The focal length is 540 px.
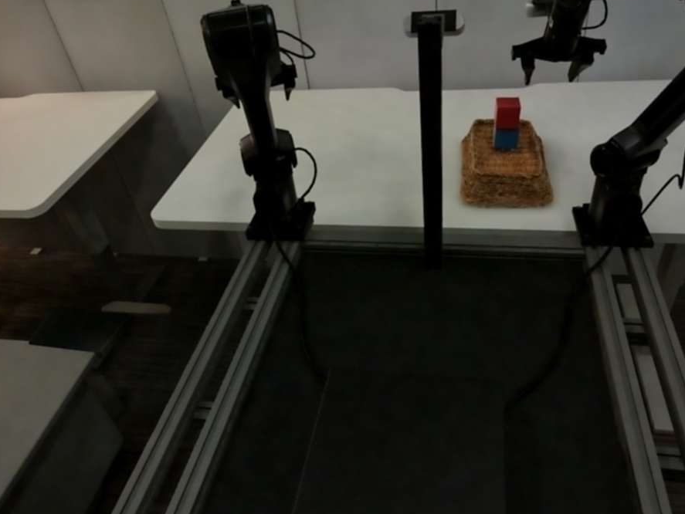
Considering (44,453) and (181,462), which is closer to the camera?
(44,453)

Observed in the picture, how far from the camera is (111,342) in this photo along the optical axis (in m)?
1.379

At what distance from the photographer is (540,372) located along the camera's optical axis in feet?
2.555

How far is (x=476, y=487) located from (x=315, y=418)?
25.3 cm

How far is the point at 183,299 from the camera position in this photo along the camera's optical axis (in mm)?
2168

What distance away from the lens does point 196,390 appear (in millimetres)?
809

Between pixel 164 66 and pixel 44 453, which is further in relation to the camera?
pixel 164 66

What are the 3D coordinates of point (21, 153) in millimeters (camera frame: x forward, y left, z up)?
(1591, 930, 301)

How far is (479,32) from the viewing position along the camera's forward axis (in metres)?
1.513

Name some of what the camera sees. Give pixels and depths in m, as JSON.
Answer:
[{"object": "wire", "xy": [290, 266], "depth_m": 0.985}, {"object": "red cube", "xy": [506, 117], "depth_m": 1.131}, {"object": "brown wicker basket", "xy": [528, 133], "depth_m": 1.246}]

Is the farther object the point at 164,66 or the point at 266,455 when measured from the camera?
the point at 164,66

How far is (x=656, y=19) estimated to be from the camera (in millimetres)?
1402

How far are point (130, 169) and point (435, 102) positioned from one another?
64.64 inches

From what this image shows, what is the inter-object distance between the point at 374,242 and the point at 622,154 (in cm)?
43.7

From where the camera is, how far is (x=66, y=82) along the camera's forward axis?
74.94 inches

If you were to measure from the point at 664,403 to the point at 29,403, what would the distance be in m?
1.649

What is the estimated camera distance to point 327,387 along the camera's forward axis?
2.366 ft

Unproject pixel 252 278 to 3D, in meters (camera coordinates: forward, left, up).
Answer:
(1.006, 0.165, -0.039)
